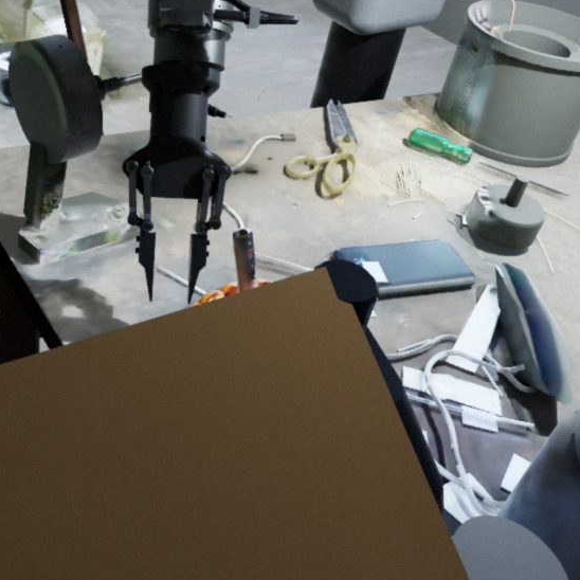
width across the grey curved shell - 4.9 centimetres.
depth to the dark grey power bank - 75.4 centimetres.
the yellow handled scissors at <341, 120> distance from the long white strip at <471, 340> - 40.6 centimetres.
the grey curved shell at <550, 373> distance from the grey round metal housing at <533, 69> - 44.5 centimetres.
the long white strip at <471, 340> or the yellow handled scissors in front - The long white strip.
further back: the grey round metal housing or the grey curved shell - The grey round metal housing.
